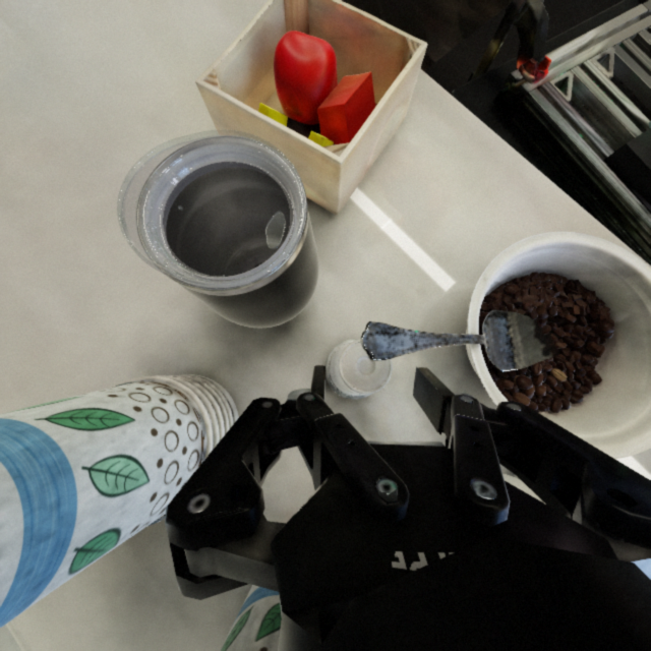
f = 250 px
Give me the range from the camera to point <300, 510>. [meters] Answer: 0.068 m
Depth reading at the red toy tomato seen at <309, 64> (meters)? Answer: 0.200 m
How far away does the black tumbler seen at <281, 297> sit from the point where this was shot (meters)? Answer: 0.141 m
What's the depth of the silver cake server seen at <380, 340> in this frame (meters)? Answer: 0.121 m
